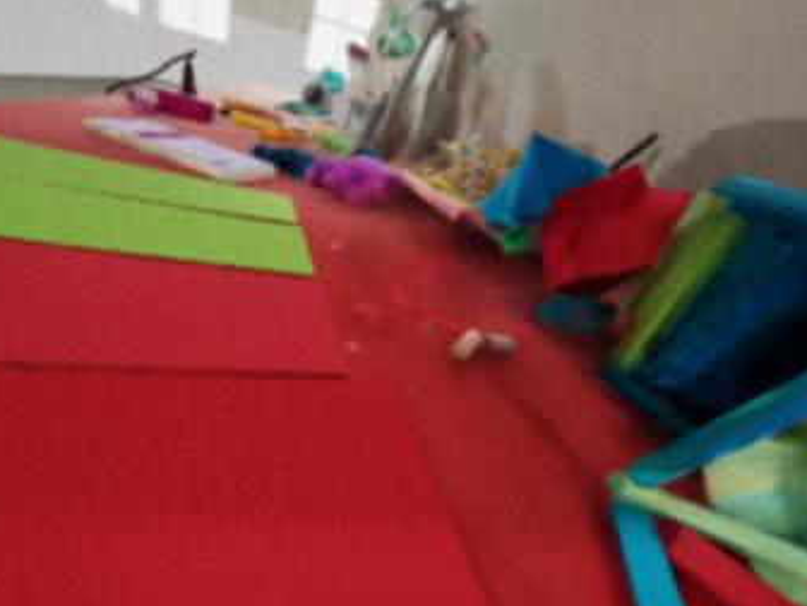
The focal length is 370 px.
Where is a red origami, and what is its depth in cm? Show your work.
Location: (577, 227)
Edge pixels: (553, 202), (655, 260)
Span in pixels = sqrt((655 - 553)**2 + (260 - 202)**2) = 117 px
Actual span ~ 7.5 cm
Depth = focal length * actual span / span in pixels = 370 * 7.5 / 117 = 23.7 cm
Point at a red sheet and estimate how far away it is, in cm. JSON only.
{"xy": [260, 323], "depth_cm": 15.1}
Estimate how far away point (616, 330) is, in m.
0.250
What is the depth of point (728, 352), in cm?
16.6
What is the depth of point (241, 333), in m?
0.142
